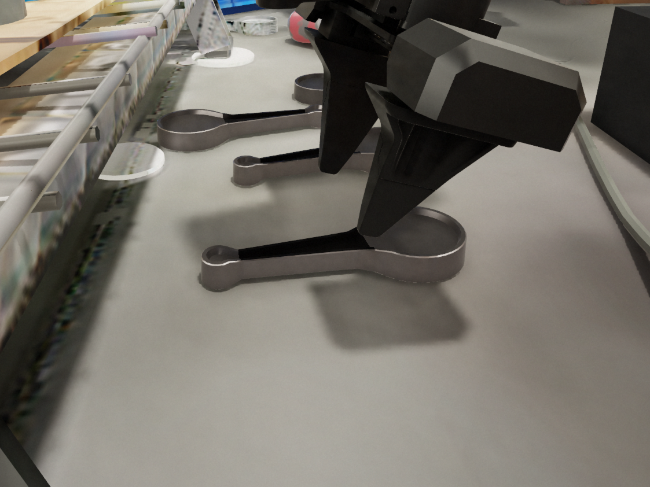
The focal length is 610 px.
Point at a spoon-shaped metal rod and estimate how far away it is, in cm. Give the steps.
Position in the image: (439, 254)
Edge pixels: (202, 251), (466, 243)
Size in the image = sqrt((466 - 202)^2 + (251 - 243)^2) = 264 px
True size: about 13.7 cm
Distance = focal length * true size / size in the image = 610 * 13.7 / 264 = 31.7 cm
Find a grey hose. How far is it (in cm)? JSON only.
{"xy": [603, 176], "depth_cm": 40.8}
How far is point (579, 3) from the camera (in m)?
1.010
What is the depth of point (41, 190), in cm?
14.2
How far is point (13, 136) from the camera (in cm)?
18.6
